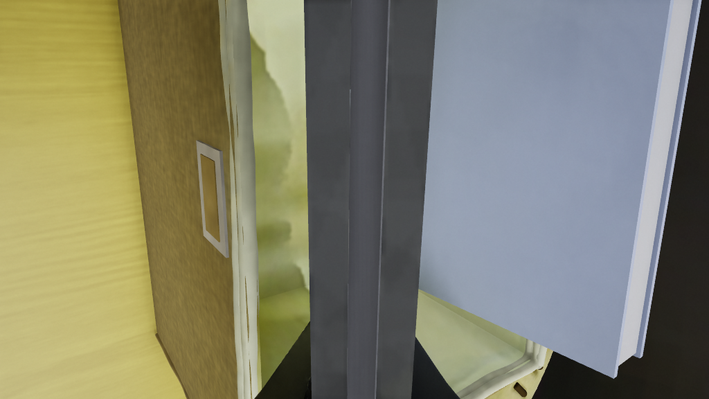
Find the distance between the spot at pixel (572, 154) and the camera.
roughly 20.7 centimeters
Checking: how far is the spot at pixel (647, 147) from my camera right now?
roughly 18.1 centimeters
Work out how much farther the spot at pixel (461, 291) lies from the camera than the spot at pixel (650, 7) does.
roughly 10.6 centimeters
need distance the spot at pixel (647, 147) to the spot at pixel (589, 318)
roughly 8.5 centimeters
